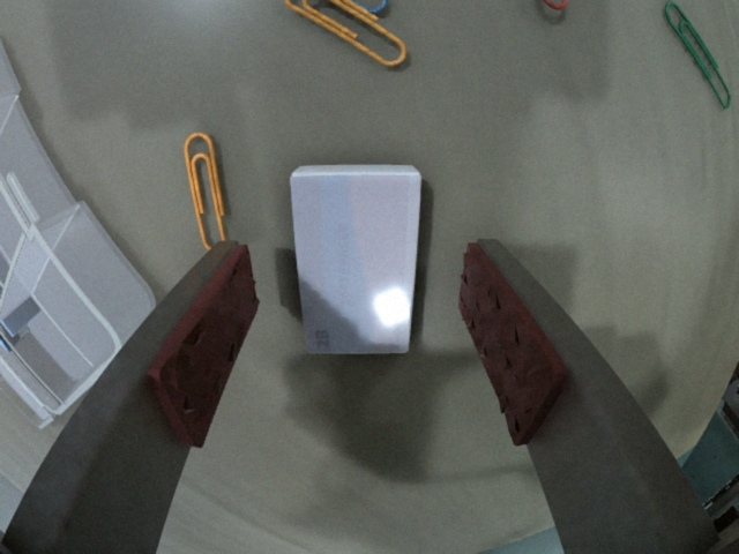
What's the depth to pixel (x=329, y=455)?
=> ~13.3 centimeters.
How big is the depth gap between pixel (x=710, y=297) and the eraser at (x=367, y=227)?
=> ~2.7 centimeters.
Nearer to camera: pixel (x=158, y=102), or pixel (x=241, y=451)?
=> Pixel (x=158, y=102).
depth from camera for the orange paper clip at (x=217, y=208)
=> ~7.8 centimeters.
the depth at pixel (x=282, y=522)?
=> ~17.9 centimeters.
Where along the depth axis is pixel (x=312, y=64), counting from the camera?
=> ~6.5 centimeters.
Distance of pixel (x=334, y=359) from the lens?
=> ~10.5 centimeters.
